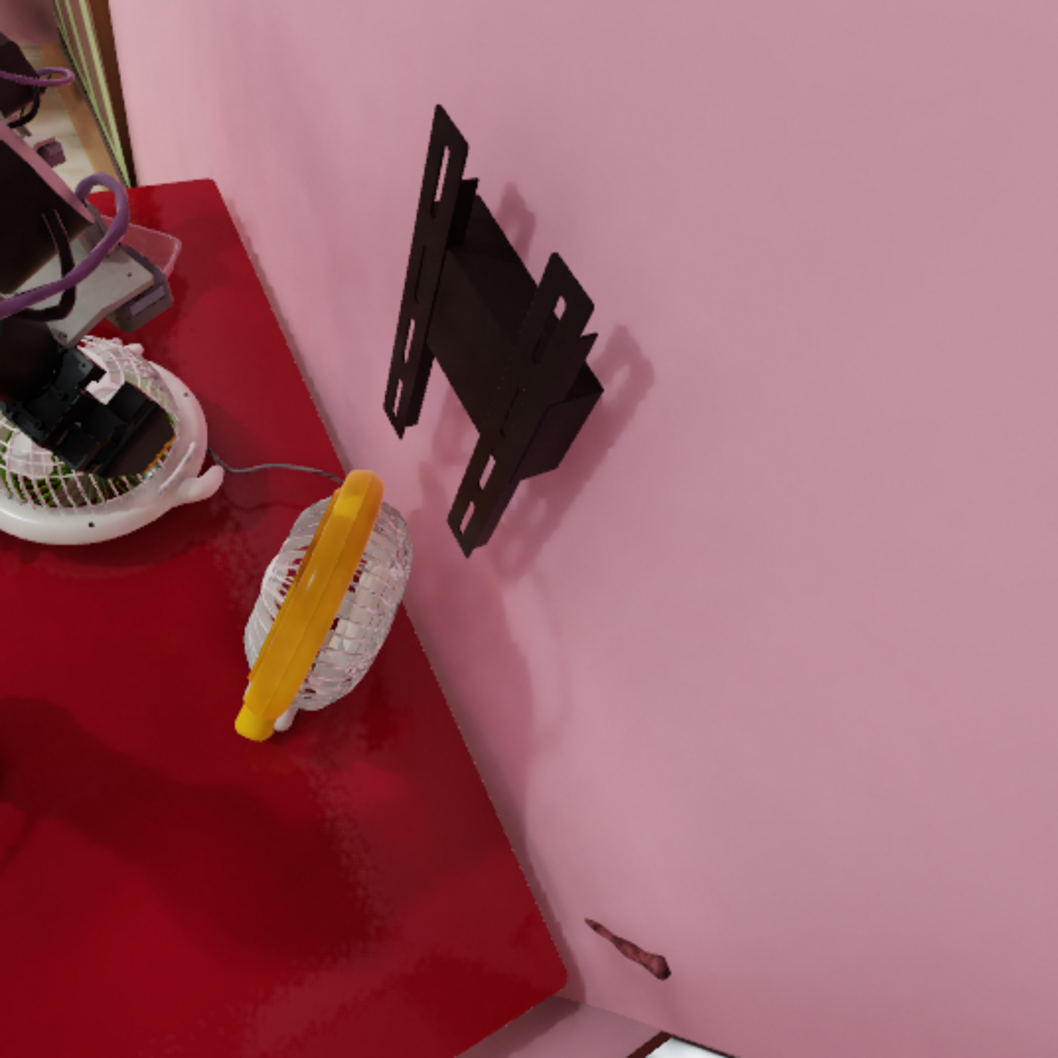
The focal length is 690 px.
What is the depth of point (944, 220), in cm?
20.6
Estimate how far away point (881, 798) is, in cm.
29.0
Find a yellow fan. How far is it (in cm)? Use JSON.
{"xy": [279, 648], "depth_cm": 53.0}
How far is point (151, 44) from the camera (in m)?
1.254
